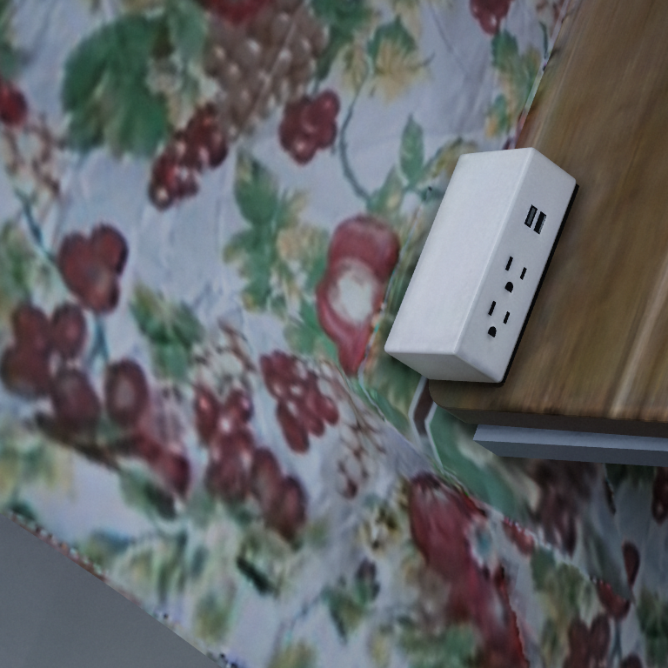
Along the viewing direction, how far away is the white power socket box at pixel (483, 275)? Measure in centimeters. Leave out the unit. Answer: 112.2
Depth reading at the spot at (637, 8)? Measure in centimeters. Leave out the unit. Answer: 121.1
I need to know which is nearer the camera, the spot at (595, 615) or the spot at (211, 424). Answer: spot at (211, 424)
What is the distance between the white power socket box at pixel (483, 275) and the spot at (657, 7), measured point to point? Measure in centimeters. Leave out the unit. Answer: 22.1
Let me know the depth of the spot at (657, 7). Measure in centimeters. Leave out the unit. Answer: 119.5
Please tell me the depth of the spot at (349, 426) as seen from the camera. Measure in centimeters. Leave out the unit. Answer: 109.6
Distance of the spot at (349, 426) relative to the spot at (637, 8)? Measure in centimeters. Leave out the unit. Answer: 34.3
Give the depth of the spot at (521, 224) relative to the camera. Measure in centimeters. Leave out the unit. Answer: 113.8
